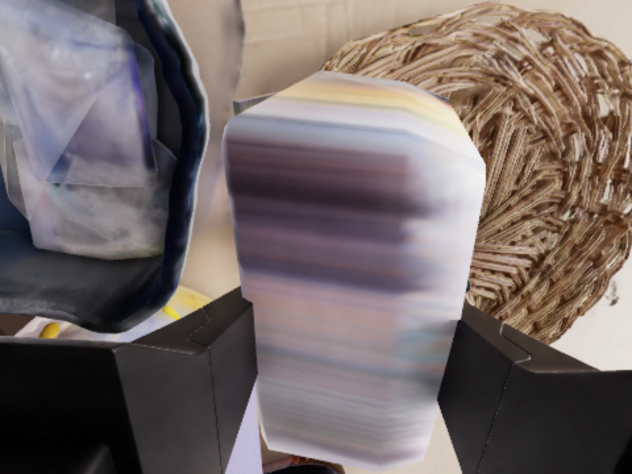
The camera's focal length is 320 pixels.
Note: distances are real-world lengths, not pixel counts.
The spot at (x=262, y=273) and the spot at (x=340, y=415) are 2 in apart.
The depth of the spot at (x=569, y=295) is 15 in.
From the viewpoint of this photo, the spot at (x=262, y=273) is 3 in away.
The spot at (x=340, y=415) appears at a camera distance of 4 in.
